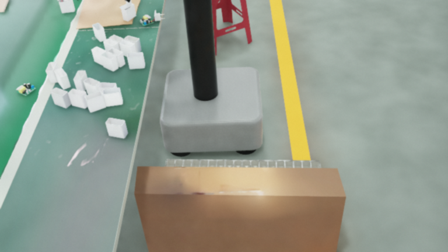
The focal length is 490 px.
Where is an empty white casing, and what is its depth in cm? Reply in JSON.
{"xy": [59, 94], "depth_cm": 175.3}
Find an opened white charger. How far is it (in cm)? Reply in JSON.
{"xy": [147, 20], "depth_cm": 212.9}
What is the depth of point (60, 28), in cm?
216.2
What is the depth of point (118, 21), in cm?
216.8
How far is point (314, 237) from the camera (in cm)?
203.3
